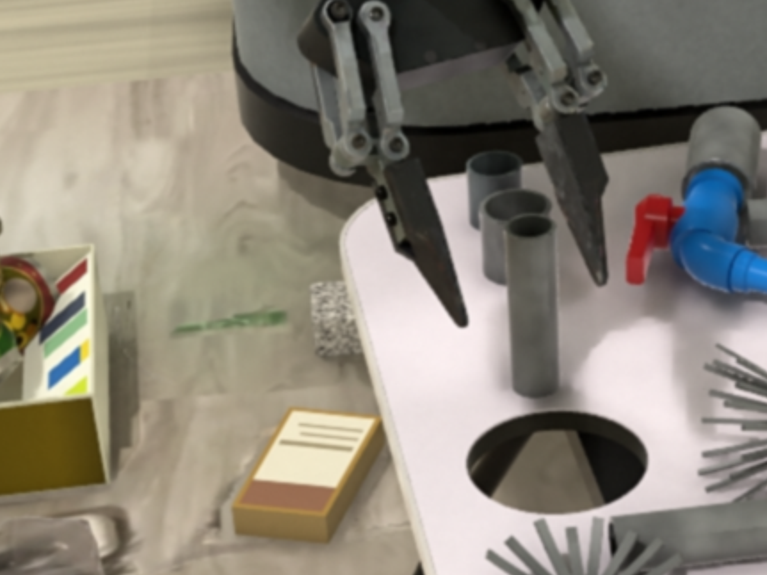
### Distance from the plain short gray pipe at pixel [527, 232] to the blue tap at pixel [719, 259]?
110 mm.

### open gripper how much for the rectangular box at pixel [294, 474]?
61 mm.

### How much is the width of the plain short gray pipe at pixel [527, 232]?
21 mm.

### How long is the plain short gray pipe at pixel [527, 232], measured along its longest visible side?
80 mm.

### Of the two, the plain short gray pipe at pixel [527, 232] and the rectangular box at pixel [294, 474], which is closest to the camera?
The plain short gray pipe.

